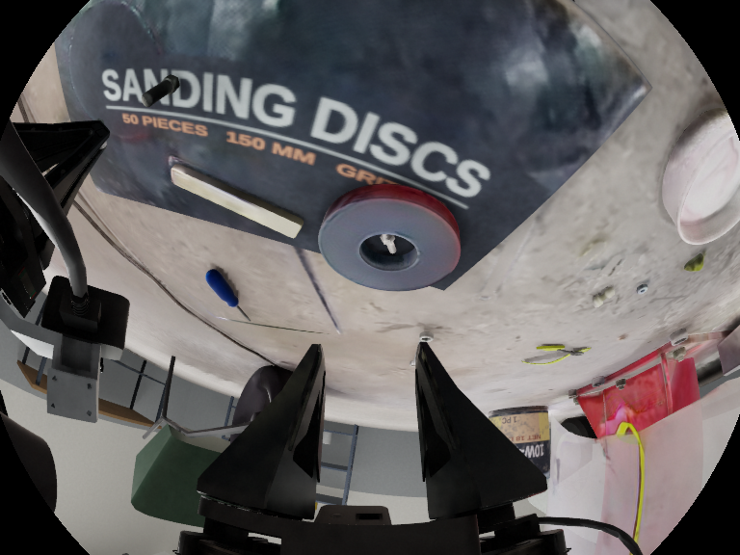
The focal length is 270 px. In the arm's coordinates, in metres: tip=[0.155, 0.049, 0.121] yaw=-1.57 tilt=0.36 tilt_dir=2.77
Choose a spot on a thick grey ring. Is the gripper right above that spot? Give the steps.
Thick grey ring: at (396, 207)
Spot straight below the gripper: (388, 231)
Gap right in the image: about 0.004 m
Gap up in the image: about 0.021 m
Image right, in the arm's axes = (cos(yaw), sin(yaw)) = (cos(-1.57), sin(-1.57)) = (0.001, -1.000)
Image up, in the arm's axes = (-sin(yaw), cos(yaw)) = (1.000, 0.001)
Move = gap right * image right + gap up * image up = 0.004 * (0.001, -1.000) + 0.021 * (1.000, 0.001) = (0.021, -0.004) m
New position = tip + move = (0.155, 0.049) + (0.021, -0.004) = (0.176, 0.045) m
Length of the move = sqrt(0.021^2 + (-0.004)^2) = 0.021 m
Lined up (within 0.02 m)? 0.021 >= 0.02, so no
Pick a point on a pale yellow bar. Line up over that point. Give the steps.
Pale yellow bar: at (236, 200)
Spot straight below the gripper: (388, 231)
Gap right in the image: about -0.105 m
Gap up in the image: about 0.012 m
Image right, in the arm's axes = (cos(yaw), sin(yaw)) = (cos(-1.57), sin(-1.57)) = (0.001, -1.000)
Image up, in the arm's axes = (-sin(yaw), cos(yaw)) = (1.000, 0.001)
Move = gap right * image right + gap up * image up = -0.105 * (0.001, -1.000) + 0.012 * (1.000, 0.001) = (0.012, 0.105) m
New position = tip + move = (0.155, 0.049) + (0.012, 0.105) = (0.167, 0.154) m
Length of the move = sqrt(0.012^2 + 0.105^2) = 0.106 m
Lined up to begin with (within 0.02 m)? 0.106 >= 0.02, so no
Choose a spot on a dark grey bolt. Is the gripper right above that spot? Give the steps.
Dark grey bolt: at (172, 83)
Spot straight below the gripper: (388, 231)
Gap right in the image: about -0.119 m
Gap up in the image: about 0.102 m
Image right, in the arm's axes = (cos(yaw), sin(yaw)) = (cos(-1.57), sin(-1.57)) = (0.001, -1.000)
Image up, in the arm's axes = (-sin(yaw), cos(yaw)) = (1.000, 0.001)
Move = gap right * image right + gap up * image up = -0.119 * (0.001, -1.000) + 0.102 * (1.000, 0.001) = (0.102, 0.119) m
New position = tip + move = (0.155, 0.049) + (0.102, 0.119) = (0.257, 0.168) m
Length of the move = sqrt(0.102^2 + 0.119^2) = 0.157 m
Lined up (within 0.02 m)? 0.157 >= 0.02, so no
